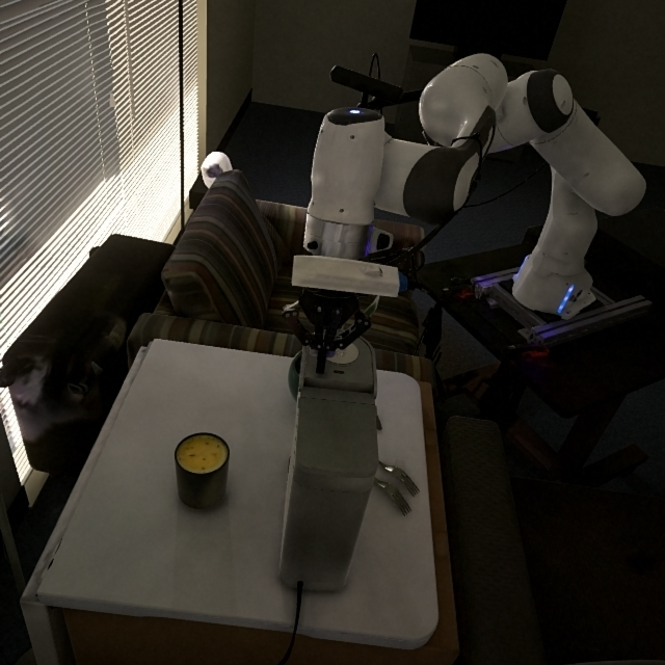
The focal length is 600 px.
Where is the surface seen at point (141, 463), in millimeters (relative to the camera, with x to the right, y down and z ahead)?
(-343, 236, 1078)

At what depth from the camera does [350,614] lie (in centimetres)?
91.5

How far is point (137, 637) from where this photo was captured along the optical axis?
0.962 m

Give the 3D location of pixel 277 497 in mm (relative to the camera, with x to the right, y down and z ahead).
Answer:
(-97, 291, 1062)

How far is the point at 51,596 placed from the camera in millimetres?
880

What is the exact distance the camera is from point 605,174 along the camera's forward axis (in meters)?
1.193

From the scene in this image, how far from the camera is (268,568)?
0.955 metres

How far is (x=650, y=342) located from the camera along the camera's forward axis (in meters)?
1.516

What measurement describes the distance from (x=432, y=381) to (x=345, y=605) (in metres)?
0.657

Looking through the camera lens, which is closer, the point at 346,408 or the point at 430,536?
the point at 346,408

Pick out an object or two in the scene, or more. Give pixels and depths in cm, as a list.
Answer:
- gray coffee maker (324, 537): 84.5 cm
- dark cylindrical container (211, 462): 98.3 cm

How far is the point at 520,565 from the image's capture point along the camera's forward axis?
42.26 inches

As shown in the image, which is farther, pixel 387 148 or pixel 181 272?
pixel 181 272

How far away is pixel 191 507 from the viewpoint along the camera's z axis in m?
1.015

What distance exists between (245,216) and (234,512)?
1011mm

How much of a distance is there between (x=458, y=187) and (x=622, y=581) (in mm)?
1004

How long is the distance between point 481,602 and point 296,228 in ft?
4.254

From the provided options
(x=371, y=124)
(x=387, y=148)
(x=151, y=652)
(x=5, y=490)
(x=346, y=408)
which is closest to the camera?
(x=371, y=124)
